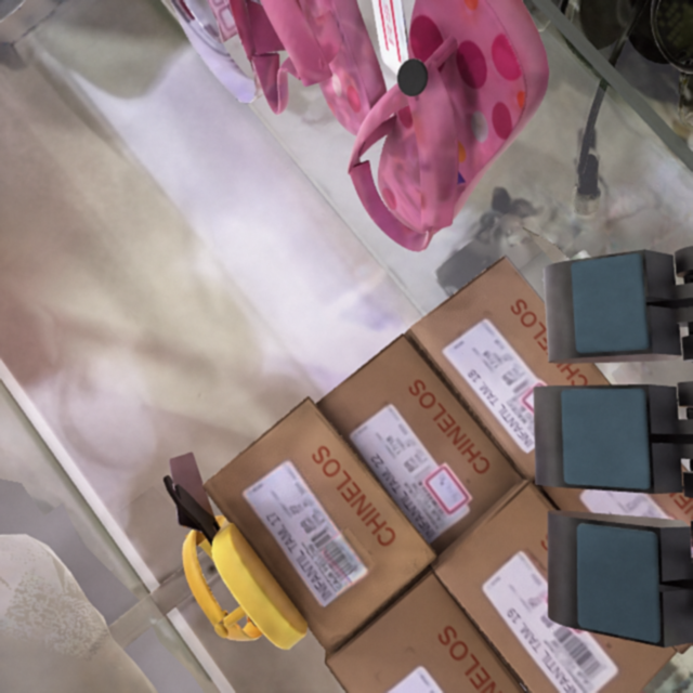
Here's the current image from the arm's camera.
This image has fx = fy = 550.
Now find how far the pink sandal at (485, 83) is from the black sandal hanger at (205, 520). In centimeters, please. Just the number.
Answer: 21.2
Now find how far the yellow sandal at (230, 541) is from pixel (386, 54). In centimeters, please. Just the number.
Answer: 21.6
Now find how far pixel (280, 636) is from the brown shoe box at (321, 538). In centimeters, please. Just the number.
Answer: 4.5
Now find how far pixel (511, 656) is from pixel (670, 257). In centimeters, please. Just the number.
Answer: 19.1
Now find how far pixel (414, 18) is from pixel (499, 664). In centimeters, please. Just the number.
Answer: 26.5
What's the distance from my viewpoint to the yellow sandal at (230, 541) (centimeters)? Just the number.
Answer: 22.9
